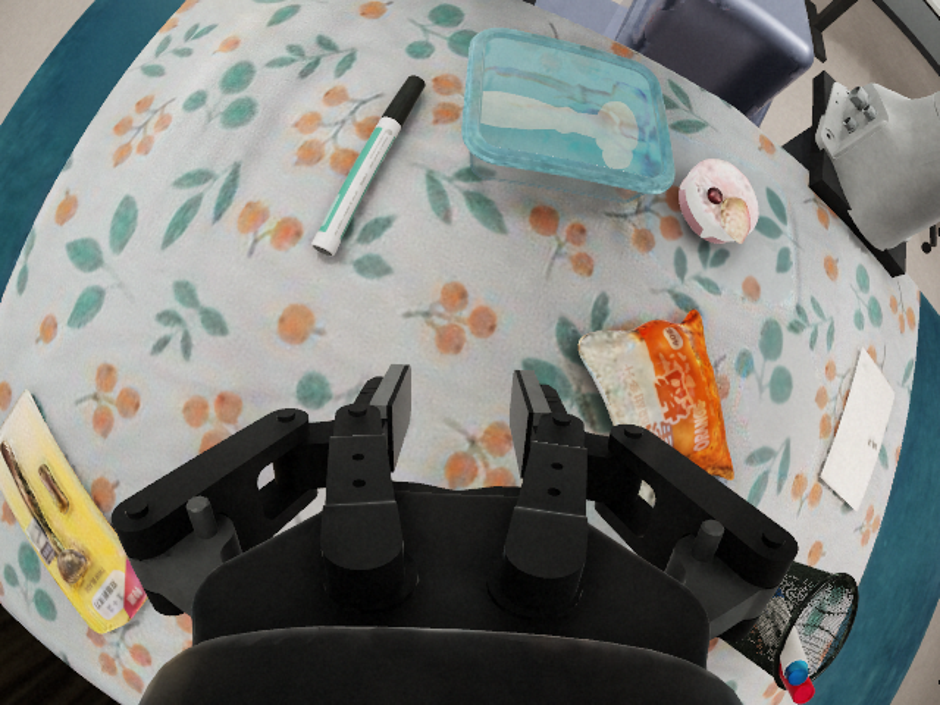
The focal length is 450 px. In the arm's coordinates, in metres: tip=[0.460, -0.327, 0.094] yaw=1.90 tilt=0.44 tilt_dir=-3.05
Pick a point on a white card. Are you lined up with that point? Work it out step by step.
White card: pixel (848, 472)
Where the gripper would land: (439, 397)
Offset right in the image ~ 0.384 m
Offset up in the image ~ -0.063 m
Image right, in the arm's axes = (cos(yaw), sin(yaw)) = (cos(1.90), sin(1.90)) = (-0.323, 0.946)
Image up, in the arm's axes = (-sin(yaw), cos(yaw)) = (-0.946, -0.323)
Move = offset right * image right + offset up * image up = 0.384 * (-0.323, 0.946) + (-0.063) * (-0.946, -0.323) = (-0.064, 0.384) m
Goal = tip + move = (0.460, -0.327) + (-0.064, 0.384) = (0.396, 0.057) m
Length of the move = sqrt((-0.064)**2 + 0.384**2) = 0.389 m
Lined up (within 0.02 m)? 0.389 >= 0.02, so no
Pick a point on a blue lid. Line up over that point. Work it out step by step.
Blue lid: pixel (579, 129)
Where the gripper would land: (439, 397)
Offset right in the image ~ 0.074 m
Offset up in the image ~ 0.170 m
Image right, in the arm's axes = (cos(yaw), sin(yaw)) = (cos(1.90), sin(1.90)) = (-0.323, 0.946)
Image up, in the arm's axes = (-sin(yaw), cos(yaw)) = (-0.946, -0.323)
Move = offset right * image right + offset up * image up = 0.074 * (-0.323, 0.946) + 0.170 * (-0.946, -0.323) = (-0.185, 0.015) m
Goal = tip + move = (0.460, -0.327) + (-0.185, 0.015) = (0.275, -0.312) m
Length of the move = sqrt((-0.185)**2 + 0.015**2) = 0.186 m
Lined up already (within 0.02 m)? 0.186 >= 0.02, so no
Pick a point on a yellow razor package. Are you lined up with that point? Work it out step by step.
Yellow razor package: pixel (34, 458)
Where the gripper would land: (439, 397)
Offset right in the image ~ -0.314 m
Offset up in the image ~ -0.075 m
Image right, in the arm's axes = (cos(yaw), sin(yaw)) = (cos(1.90), sin(1.90)) = (-0.323, 0.946)
Image up, in the arm's axes = (-sin(yaw), cos(yaw)) = (-0.946, -0.323)
Move = offset right * image right + offset up * image up = -0.314 * (-0.323, 0.946) + (-0.075) * (-0.946, -0.323) = (0.172, -0.273) m
Goal = tip + move = (0.460, -0.327) + (0.172, -0.273) = (0.632, -0.600) m
Length of the move = sqrt(0.172**2 + (-0.273)**2) = 0.323 m
Lined up (within 0.02 m)? 0.323 >= 0.02, so no
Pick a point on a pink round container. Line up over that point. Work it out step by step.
Pink round container: pixel (724, 190)
Where the gripper would land: (439, 397)
Offset right in the image ~ 0.198 m
Offset up in the image ~ 0.159 m
Image right, in the arm's axes = (cos(yaw), sin(yaw)) = (cos(1.90), sin(1.90)) = (-0.323, 0.946)
Image up, in the arm's axes = (-sin(yaw), cos(yaw)) = (-0.946, -0.323)
Move = offset right * image right + offset up * image up = 0.198 * (-0.323, 0.946) + 0.159 * (-0.946, -0.323) = (-0.214, 0.136) m
Goal = tip + move = (0.460, -0.327) + (-0.214, 0.136) = (0.246, -0.191) m
Length of the move = sqrt((-0.214)**2 + 0.136**2) = 0.254 m
Lined up already (within 0.02 m)? 0.254 >= 0.02, so no
